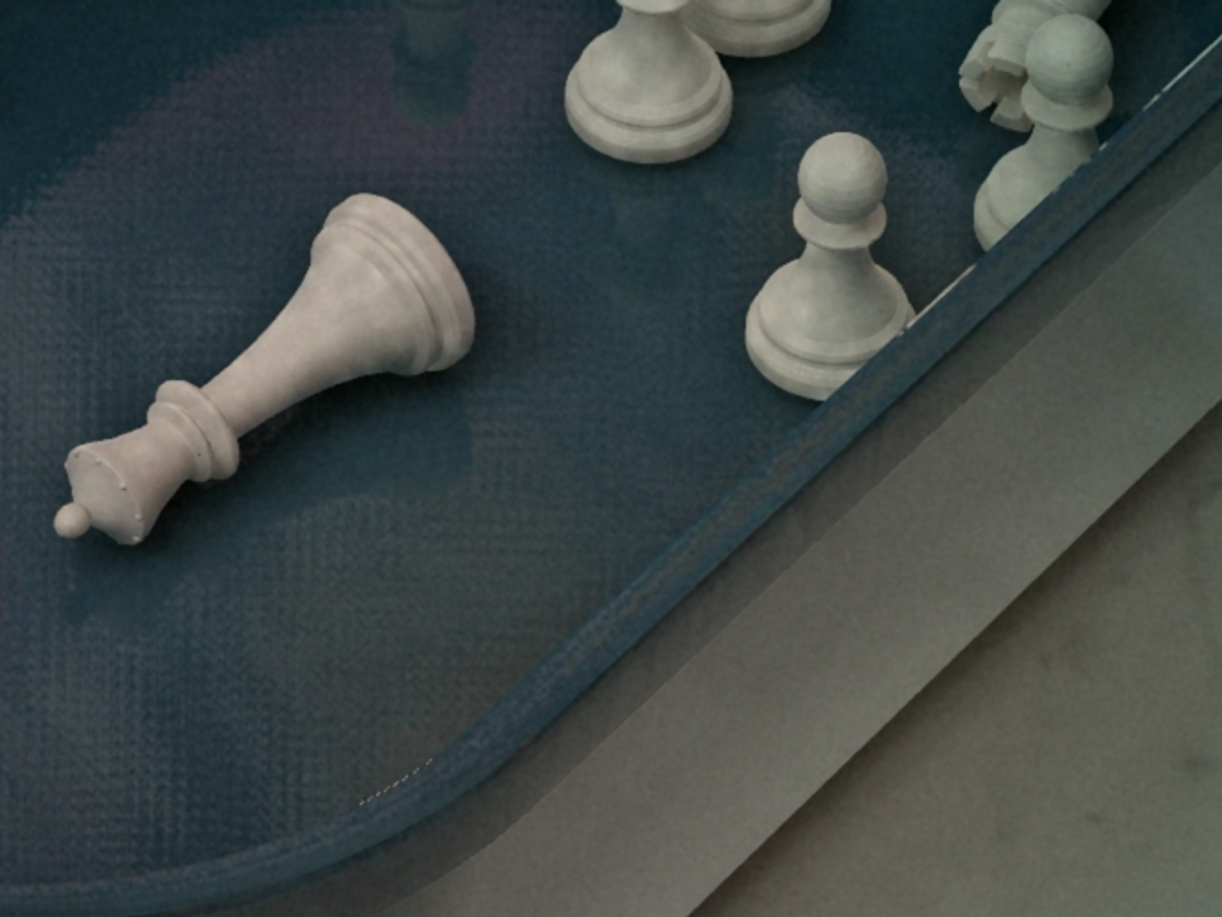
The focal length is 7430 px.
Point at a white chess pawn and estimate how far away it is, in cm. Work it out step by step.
Position in the image: (669, 103)
Endpoints: (565, 81), (729, 81)
Apparent size = 729 - 565 = 164 px
Real size ~ 1.6 cm
Depth = focal length * real size / apparent size = 7430 * 1.6 / 164 = 72.5 cm
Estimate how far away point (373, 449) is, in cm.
68.8
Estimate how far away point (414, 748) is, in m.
0.662
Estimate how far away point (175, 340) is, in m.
0.698
